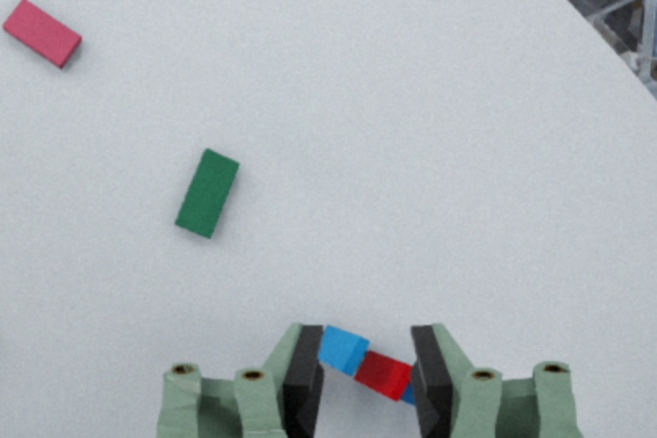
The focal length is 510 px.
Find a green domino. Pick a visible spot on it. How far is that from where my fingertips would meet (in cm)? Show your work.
Where the fingertips would meet: at (367, 352), depth ≈ 17.7 cm
Green domino: at (200, 198), depth ≈ 25.7 cm
Forward = object depth - fingertip depth = 25.7 - 17.7 = 8.0 cm
Right of the fingertips ≈ -8.7 cm
Down from the fingertips ≈ -4.8 cm
Total distance = √(forward² + right² + down²) = √(8.0² + (-8.7)² + (-4.8)²) = 12.8 cm
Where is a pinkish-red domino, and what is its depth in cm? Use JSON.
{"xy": [31, 17], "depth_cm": 23.1}
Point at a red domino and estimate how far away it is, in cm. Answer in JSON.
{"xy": [379, 370], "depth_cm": 26.4}
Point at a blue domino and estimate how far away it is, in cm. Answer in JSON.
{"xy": [332, 347], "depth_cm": 25.7}
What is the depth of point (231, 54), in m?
0.286
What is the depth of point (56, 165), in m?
0.232
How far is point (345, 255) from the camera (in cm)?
29.4
